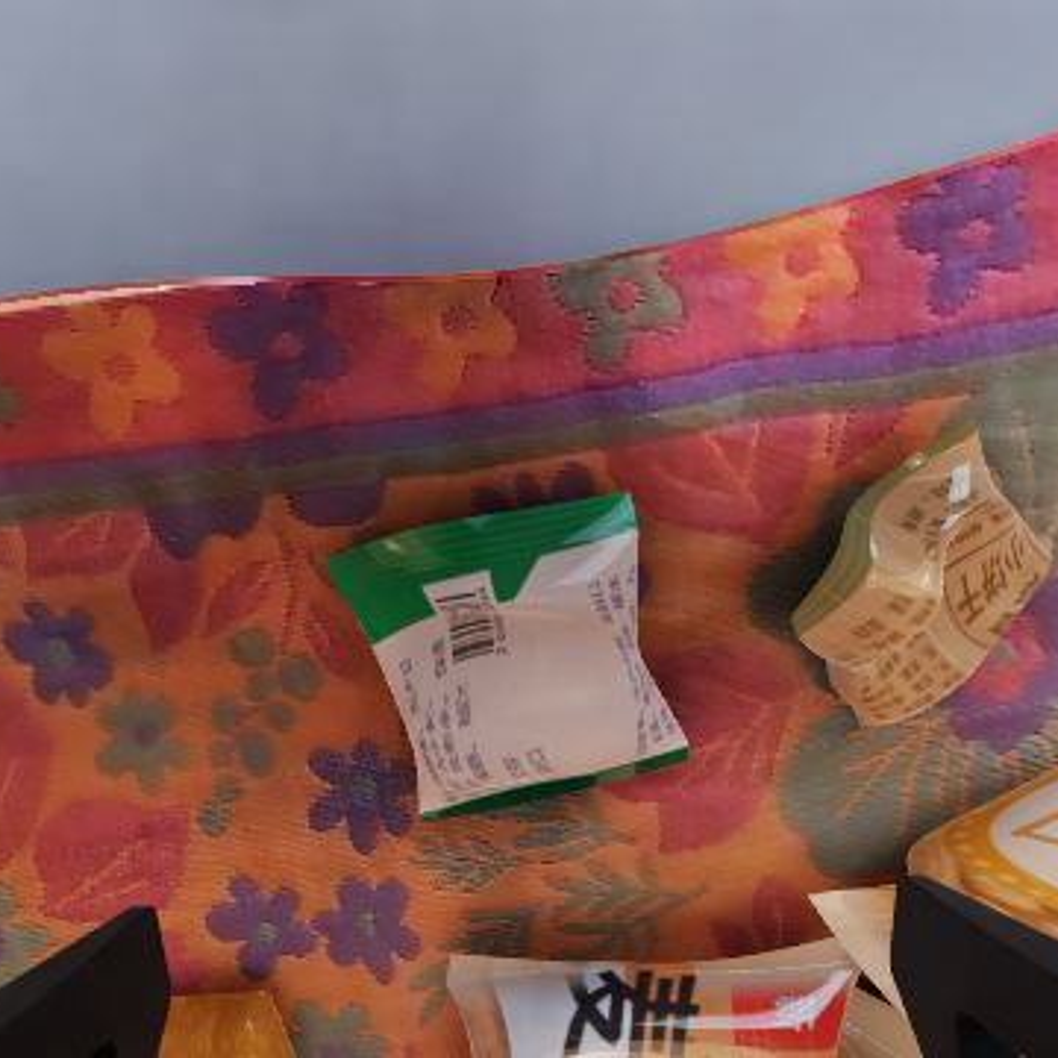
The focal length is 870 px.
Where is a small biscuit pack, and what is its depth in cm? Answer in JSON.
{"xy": [938, 530], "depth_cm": 17.6}
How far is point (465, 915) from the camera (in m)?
0.24
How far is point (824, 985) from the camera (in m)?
0.21
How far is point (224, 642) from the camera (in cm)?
22.0
